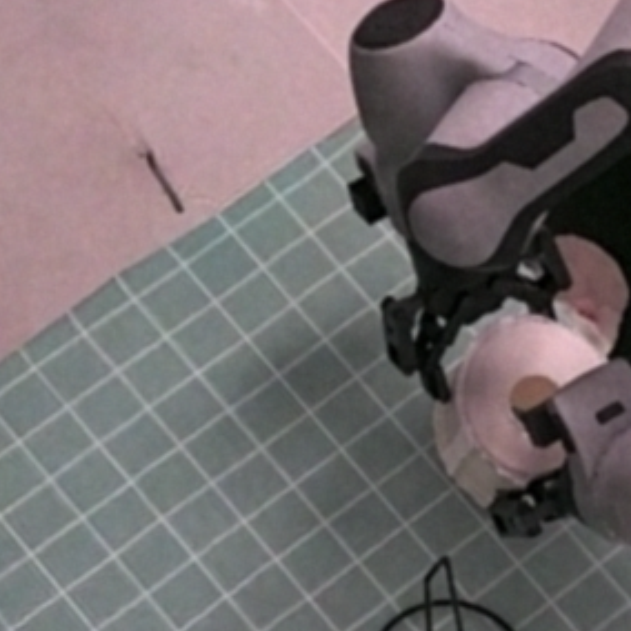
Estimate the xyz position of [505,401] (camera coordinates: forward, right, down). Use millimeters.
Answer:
(2665, 140, 63)

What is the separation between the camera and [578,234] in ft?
11.80

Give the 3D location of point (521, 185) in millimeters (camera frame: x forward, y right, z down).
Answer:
(2391, 136, -86)

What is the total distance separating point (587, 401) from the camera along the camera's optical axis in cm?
252.0

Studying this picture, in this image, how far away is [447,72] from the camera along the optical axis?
249.5 cm

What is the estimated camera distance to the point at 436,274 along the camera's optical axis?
2619 mm

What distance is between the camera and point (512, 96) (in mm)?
2461

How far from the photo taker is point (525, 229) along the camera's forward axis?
242.1 centimetres

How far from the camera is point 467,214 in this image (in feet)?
7.93

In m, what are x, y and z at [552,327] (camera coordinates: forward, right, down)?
(2.684, 0.175, 0.009)

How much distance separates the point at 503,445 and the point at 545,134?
0.37 m

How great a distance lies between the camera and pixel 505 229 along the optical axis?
7.941ft

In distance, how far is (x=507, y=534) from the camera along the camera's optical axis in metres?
2.63

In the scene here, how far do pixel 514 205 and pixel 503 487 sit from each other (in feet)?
1.13
